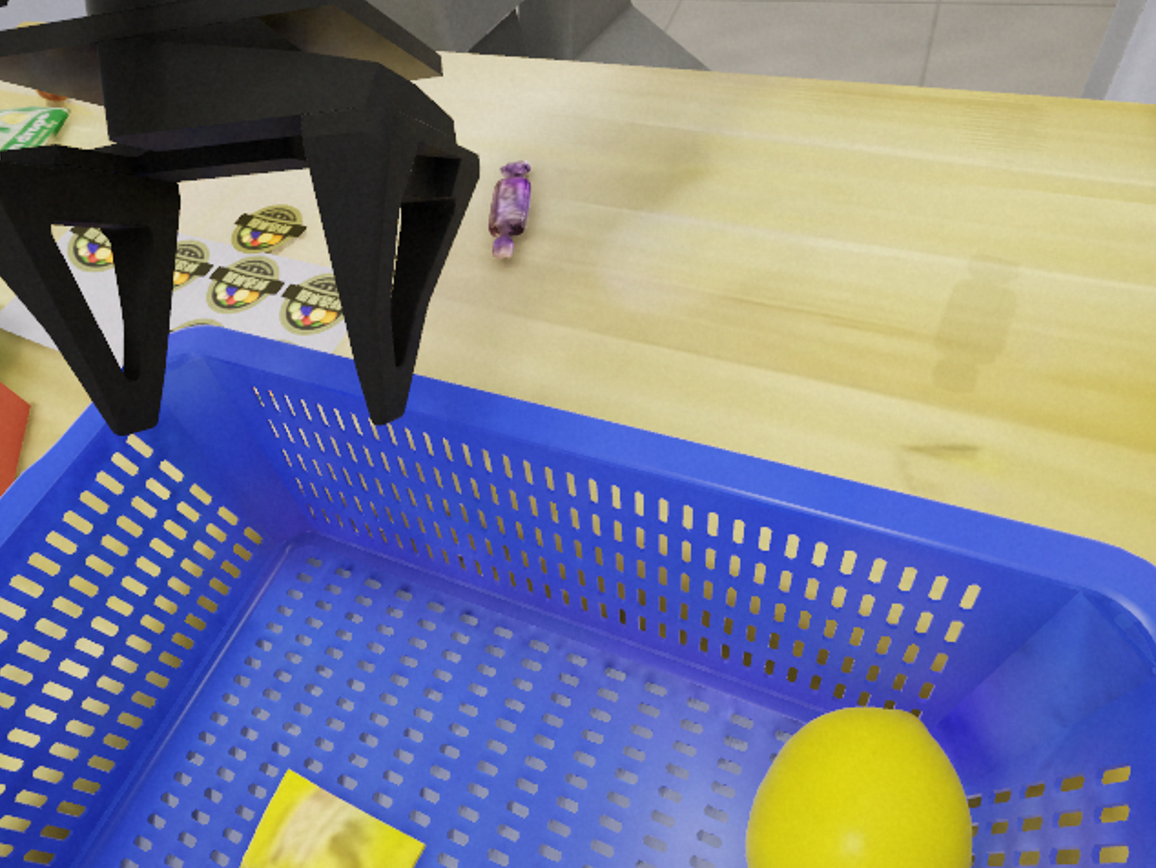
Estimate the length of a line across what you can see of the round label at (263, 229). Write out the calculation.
Physical size ~ 4.8 cm
Opposite edges: (231, 239), (302, 218)
Size in pixels = sqrt((302 - 231)**2 + (239 - 218)**2) = 74 px
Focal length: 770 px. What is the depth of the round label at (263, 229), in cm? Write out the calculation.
Distance from the camera = focal length * physical size / size in pixels = 770 * 4.8 / 74 = 49.9 cm
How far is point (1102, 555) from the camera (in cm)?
18.7
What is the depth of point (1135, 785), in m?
0.17
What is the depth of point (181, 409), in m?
0.30
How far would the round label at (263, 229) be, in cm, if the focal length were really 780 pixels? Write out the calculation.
Distance from the camera = focal length * physical size / size in pixels = 780 * 4.8 / 74 = 50.6 cm
